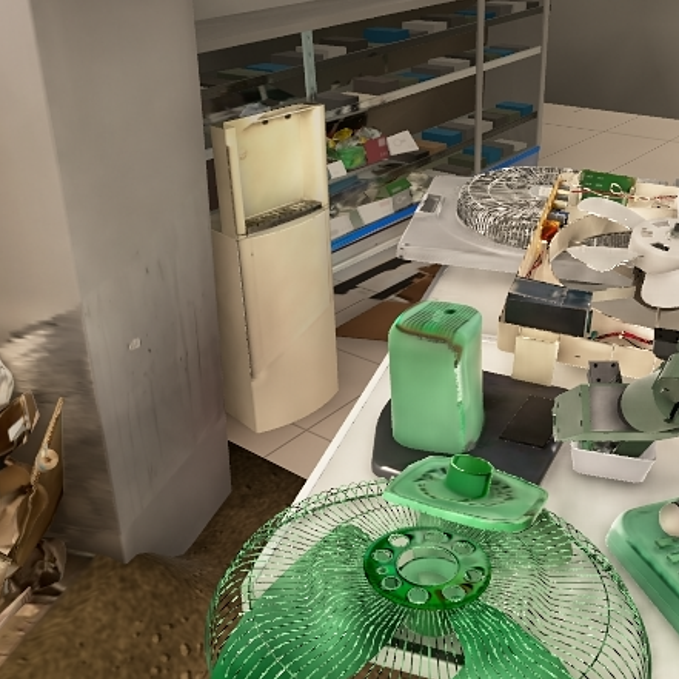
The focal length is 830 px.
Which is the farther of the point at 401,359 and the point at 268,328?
the point at 268,328

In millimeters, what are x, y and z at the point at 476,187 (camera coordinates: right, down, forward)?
(245, -272, 1489)

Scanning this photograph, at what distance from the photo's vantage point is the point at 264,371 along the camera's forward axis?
2.063 metres

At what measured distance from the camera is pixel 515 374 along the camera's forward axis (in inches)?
41.44

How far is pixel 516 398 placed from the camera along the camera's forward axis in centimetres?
101.7

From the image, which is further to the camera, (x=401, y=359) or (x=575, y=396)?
(x=401, y=359)

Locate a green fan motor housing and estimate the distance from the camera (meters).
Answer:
(442, 330), 0.874 meters

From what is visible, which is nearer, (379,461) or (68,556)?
(379,461)

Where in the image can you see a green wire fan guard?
[419,536]

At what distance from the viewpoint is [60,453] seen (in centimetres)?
146.5

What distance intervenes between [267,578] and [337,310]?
6.814ft

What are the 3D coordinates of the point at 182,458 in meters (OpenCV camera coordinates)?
(-0.329, 0.248, 1.732)

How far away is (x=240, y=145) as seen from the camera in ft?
6.215

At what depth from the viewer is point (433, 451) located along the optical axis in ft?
2.991

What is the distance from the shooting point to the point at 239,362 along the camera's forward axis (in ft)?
6.812

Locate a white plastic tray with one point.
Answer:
(621,464)

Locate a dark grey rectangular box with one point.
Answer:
[558, 301]

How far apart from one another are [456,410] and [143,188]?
2.666ft

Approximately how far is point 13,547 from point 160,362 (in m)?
0.431

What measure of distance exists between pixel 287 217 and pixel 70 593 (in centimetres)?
97.4

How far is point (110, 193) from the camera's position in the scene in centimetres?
136.2
